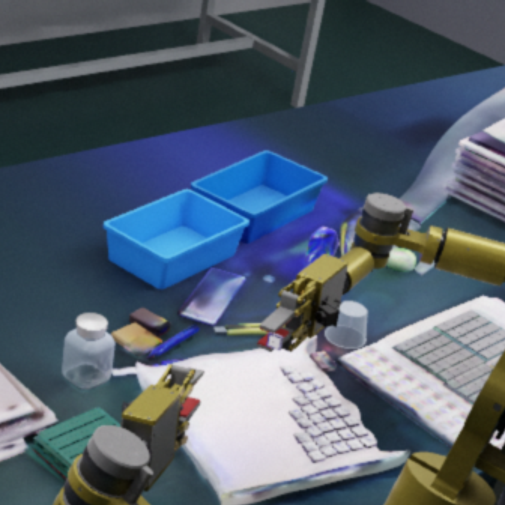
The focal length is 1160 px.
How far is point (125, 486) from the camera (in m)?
1.149
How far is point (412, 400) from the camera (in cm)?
190.8
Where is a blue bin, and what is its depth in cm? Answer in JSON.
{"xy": [175, 238], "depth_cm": 227.6}
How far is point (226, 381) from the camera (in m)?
1.847
